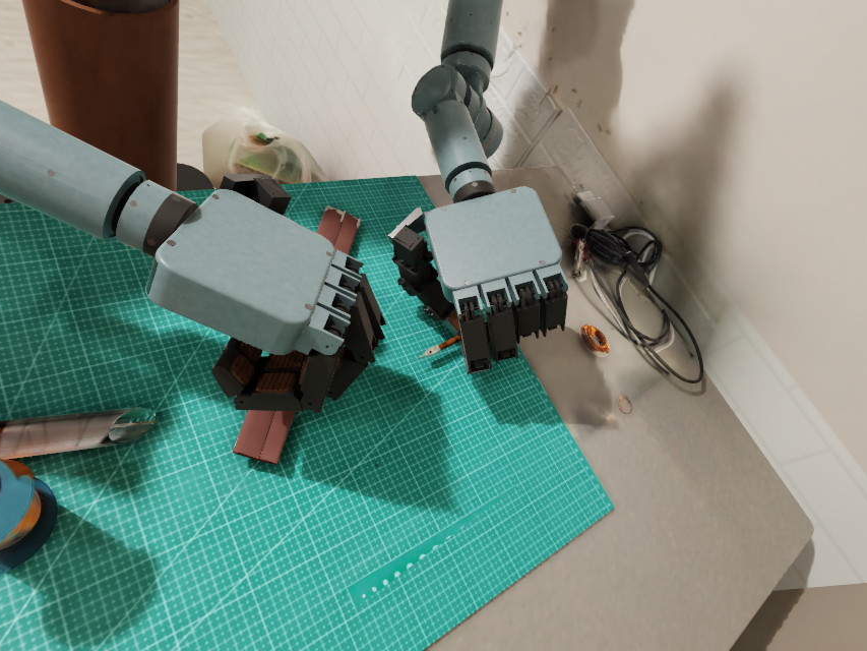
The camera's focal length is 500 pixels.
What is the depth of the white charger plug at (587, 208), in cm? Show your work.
True span ≈ 6.5 cm
Edges: (574, 195), (605, 225)
Span in pixels = √((605 − 574)² + (225 − 195)²) = 43 px
Distance from the camera = focal length × true span ÷ span in pixels = 500 × 6.5 ÷ 43 = 75.6 cm
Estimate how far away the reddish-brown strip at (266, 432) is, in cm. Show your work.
True span ≈ 3.4 cm
Edges: (243, 425), (286, 439)
Span in pixels = √((286 − 243)² + (439 − 425)²) = 45 px
Distance from the camera = focal length × true span ÷ span in pixels = 500 × 3.4 ÷ 45 = 37.8 cm
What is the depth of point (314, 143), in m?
1.522
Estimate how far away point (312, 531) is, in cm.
37.9
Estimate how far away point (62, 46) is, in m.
0.557
